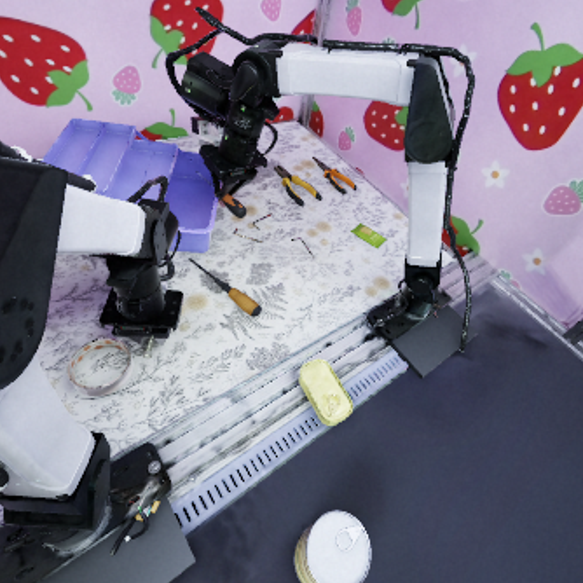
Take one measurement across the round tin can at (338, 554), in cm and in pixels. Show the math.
Actual span ≈ 9.2 cm
Edge pixels: (295, 554), (371, 554)
Span in pixels = 371 - 295 = 76 px
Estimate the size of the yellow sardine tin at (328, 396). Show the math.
Actual span ≈ 10.5 cm
Edge pixels: (308, 362), (342, 420)
Span in pixels = √((342 - 308)² + (420 - 362)²) = 67 px
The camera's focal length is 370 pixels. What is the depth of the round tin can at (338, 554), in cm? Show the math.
Distance from the camera = focal length × actual span / span in pixels = 370 × 9.2 / 76 = 44.8 cm
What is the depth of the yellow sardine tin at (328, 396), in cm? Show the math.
Distance from the camera = focal length × actual span / span in pixels = 370 × 10.5 / 67 = 58.0 cm
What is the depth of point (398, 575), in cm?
47.8
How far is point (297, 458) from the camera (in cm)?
54.5
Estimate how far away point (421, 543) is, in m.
0.506
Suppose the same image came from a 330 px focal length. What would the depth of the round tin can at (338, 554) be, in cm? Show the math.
Distance from the camera = focal length × actual span / span in pixels = 330 × 9.2 / 76 = 39.9 cm
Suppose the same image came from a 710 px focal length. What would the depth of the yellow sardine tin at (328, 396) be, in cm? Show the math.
Distance from the camera = focal length × actual span / span in pixels = 710 × 10.5 / 67 = 111.3 cm
